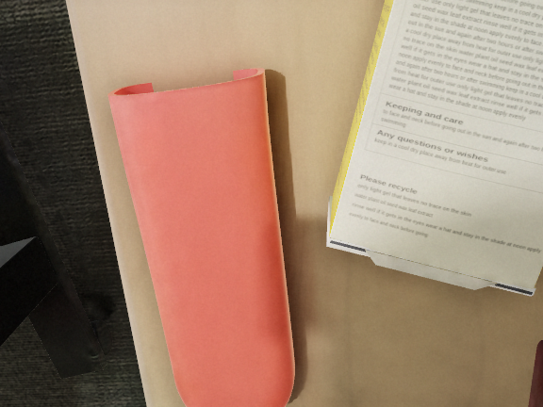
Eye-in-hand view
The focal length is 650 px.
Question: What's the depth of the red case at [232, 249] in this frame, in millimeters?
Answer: About 175 mm

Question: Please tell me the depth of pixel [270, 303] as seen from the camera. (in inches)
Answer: About 7.2 in

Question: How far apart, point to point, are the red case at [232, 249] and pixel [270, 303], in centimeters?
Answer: About 2.0 cm

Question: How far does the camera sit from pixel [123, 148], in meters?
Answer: About 0.171 m

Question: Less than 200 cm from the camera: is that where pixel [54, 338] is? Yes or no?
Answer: Yes

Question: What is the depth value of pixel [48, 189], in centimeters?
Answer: About 102.7 cm

